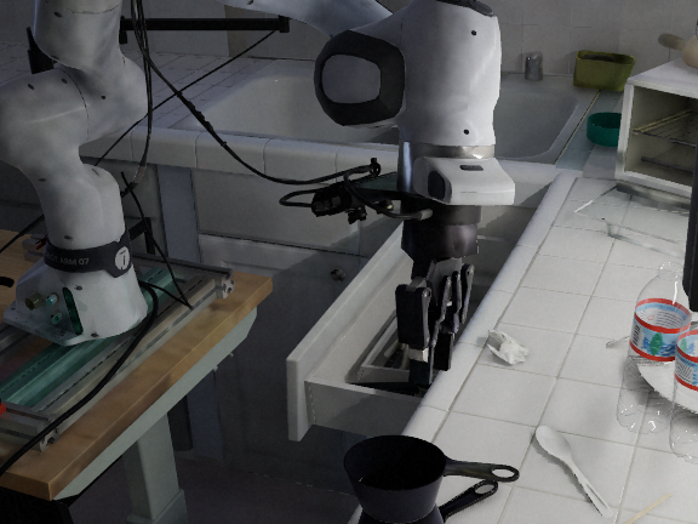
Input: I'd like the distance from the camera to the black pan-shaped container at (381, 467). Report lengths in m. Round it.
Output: Roughly 1.0 metres.
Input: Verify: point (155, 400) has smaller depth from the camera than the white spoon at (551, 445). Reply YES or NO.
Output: NO
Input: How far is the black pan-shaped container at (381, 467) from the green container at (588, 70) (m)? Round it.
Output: It comes to 1.5 metres.
